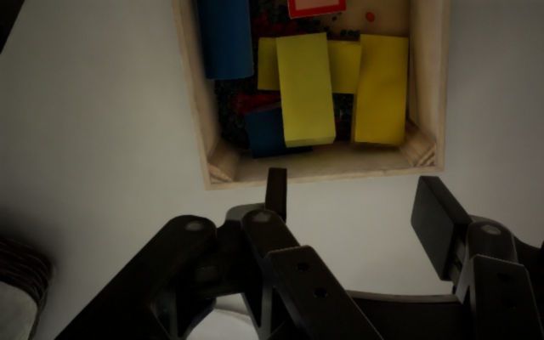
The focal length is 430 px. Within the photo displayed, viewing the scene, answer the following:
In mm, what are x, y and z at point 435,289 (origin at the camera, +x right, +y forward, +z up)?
(127, 335, -92)

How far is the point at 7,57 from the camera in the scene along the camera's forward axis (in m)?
0.279

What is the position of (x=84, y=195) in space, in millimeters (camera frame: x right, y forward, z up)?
(-136, 314, -18)

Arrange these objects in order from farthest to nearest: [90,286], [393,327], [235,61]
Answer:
[90,286], [235,61], [393,327]

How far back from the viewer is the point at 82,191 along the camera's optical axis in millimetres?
313

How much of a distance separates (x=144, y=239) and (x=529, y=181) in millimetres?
280

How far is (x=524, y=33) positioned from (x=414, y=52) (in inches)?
2.88

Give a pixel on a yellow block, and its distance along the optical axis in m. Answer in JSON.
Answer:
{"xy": [383, 119], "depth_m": 0.256}

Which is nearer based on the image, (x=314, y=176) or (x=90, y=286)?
(x=314, y=176)

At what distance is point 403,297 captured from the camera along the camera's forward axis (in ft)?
0.327

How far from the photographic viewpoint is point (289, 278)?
9.2 centimetres

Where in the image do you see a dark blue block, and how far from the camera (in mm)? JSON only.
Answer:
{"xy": [265, 129], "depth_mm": 265}

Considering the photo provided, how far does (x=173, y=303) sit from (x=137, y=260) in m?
0.013

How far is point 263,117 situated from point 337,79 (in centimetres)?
4.9

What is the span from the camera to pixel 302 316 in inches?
3.26

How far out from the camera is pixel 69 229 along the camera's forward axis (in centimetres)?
32.5

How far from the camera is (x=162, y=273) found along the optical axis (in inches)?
3.87

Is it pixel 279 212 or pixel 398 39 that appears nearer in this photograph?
pixel 279 212

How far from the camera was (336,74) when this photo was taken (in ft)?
0.835
